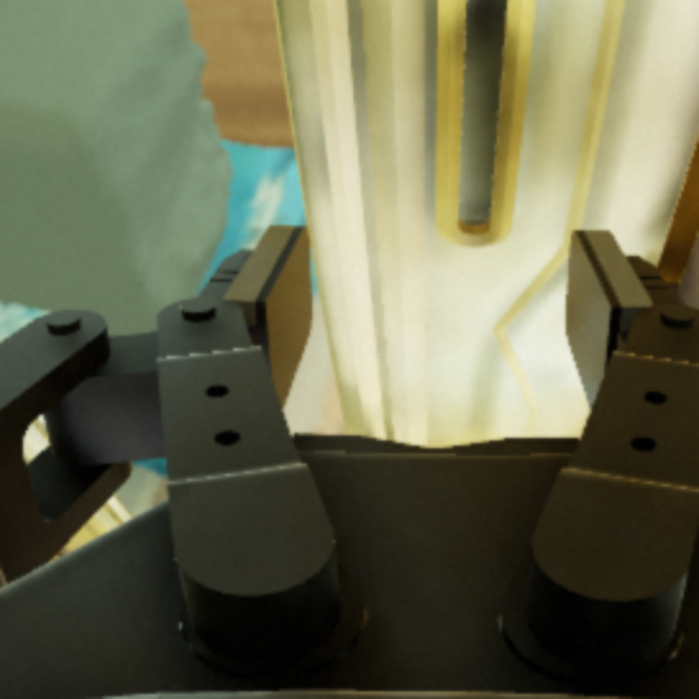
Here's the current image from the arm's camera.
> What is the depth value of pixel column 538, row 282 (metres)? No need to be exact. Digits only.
0.22
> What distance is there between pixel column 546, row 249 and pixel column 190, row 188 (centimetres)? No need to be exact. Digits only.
9
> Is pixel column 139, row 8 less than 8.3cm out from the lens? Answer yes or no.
No
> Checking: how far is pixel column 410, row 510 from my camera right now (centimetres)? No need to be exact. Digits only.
8
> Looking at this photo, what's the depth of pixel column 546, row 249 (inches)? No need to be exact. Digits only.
8
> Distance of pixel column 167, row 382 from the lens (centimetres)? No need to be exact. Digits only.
9
